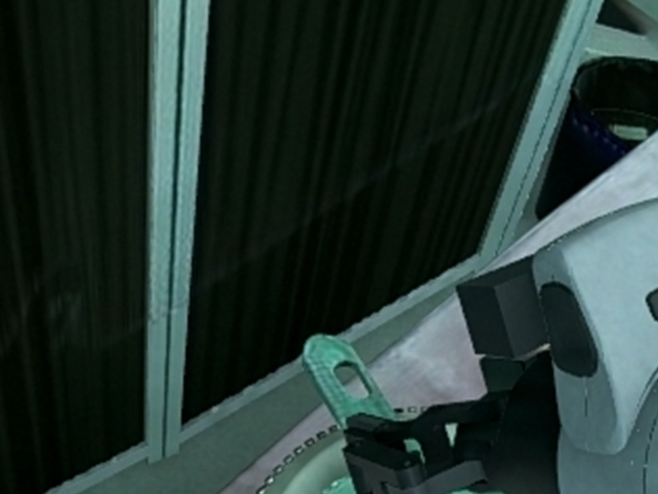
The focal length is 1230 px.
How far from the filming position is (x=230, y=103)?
3.777ft

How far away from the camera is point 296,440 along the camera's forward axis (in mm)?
796

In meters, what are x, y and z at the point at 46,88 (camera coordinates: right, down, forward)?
(-0.224, -0.126, 1.000)

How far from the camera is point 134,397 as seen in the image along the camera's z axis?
144.9 centimetres

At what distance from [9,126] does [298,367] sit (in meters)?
0.740

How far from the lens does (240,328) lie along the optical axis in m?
1.484

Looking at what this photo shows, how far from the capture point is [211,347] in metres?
1.469

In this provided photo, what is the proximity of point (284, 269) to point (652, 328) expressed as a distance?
108.3cm

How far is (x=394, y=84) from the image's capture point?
1321 millimetres

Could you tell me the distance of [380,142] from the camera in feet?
4.560

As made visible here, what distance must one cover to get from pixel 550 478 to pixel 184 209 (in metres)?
0.833

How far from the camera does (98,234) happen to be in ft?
3.866

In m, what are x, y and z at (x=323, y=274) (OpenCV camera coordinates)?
(-0.006, 0.034, 1.527)

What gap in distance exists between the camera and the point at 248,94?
1160 millimetres

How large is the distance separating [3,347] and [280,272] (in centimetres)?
35.4

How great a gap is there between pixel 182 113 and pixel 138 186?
0.316 ft

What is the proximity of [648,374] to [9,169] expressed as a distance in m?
0.765

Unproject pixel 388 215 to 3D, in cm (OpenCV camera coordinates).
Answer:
(7.4, -3.9, 153.0)
